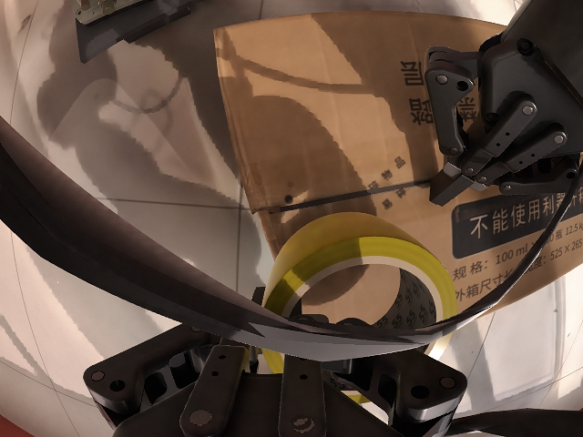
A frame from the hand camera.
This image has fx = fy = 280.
which of point (x=428, y=320) and point (x=69, y=328) does the camera see from farther away
Point (x=69, y=328).
From the camera's point of view, is point (x=147, y=171) or point (x=62, y=365) farther away?
Point (x=62, y=365).
Estimate how far from the lens point (x=230, y=379) is.
About 0.073 meters.
need distance point (x=69, y=328) to point (x=373, y=70)
About 0.769 meters.
How far off is point (x=198, y=49) from whoever took this picture?
About 0.412 meters.
what depth is point (x=373, y=70) at
About 0.176 meters.
